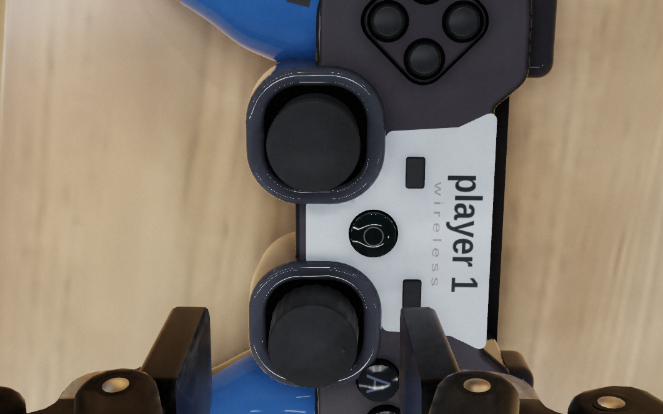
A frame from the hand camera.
Along the viewing direction, how far away is point 540,293?
(A) 126 mm (B) 499 mm (C) 250 mm
Answer:
(C)
Along the viewing direction, how far away is point 58,137?
(A) 337 mm (B) 473 mm (C) 662 mm (D) 241 mm
Answer:
(D)
Along the viewing direction, how far away is point 465,221?
(A) 48 mm (B) 99 mm (C) 24 mm (D) 203 mm
Answer:
(D)
Along the viewing direction, how far away is point 365,263?
(A) 1192 mm (B) 206 mm (C) 663 mm (D) 369 mm
Answer:
(B)
Along the viewing direction, how far away is point 154,399?
(A) 132 mm (B) 213 mm
Answer:
(A)
Along the viewing direction, how far away is point 547,318?
(A) 180 mm (B) 252 mm
Answer:
(B)
How far back from the lens is point 656,147?
(A) 423 mm (B) 137 mm (C) 743 mm (D) 241 mm
Answer:
(D)
